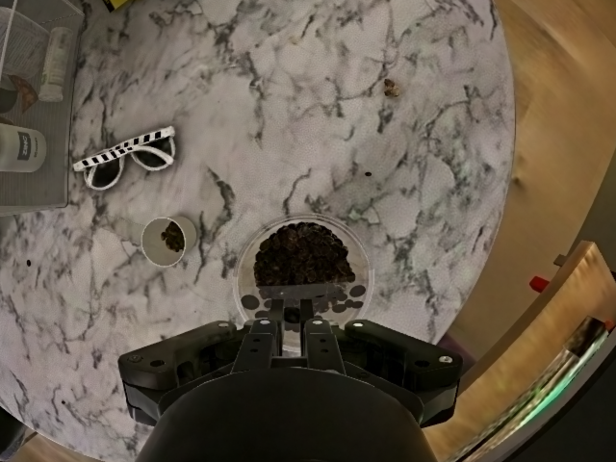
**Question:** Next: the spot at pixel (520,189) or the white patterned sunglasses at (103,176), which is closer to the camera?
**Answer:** the white patterned sunglasses at (103,176)

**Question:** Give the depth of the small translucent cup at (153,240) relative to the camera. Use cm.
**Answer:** 33.3 cm

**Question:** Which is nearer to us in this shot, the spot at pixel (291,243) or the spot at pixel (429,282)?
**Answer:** the spot at pixel (291,243)

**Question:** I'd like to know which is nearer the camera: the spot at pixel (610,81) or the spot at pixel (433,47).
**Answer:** the spot at pixel (433,47)

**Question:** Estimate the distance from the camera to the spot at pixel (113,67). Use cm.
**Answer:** 33.3 cm

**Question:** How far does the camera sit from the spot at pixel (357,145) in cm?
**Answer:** 35.3 cm

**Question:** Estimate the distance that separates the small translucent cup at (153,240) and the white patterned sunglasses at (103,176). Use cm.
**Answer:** 9.9 cm

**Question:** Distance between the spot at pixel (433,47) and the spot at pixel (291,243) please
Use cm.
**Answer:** 27.2 cm

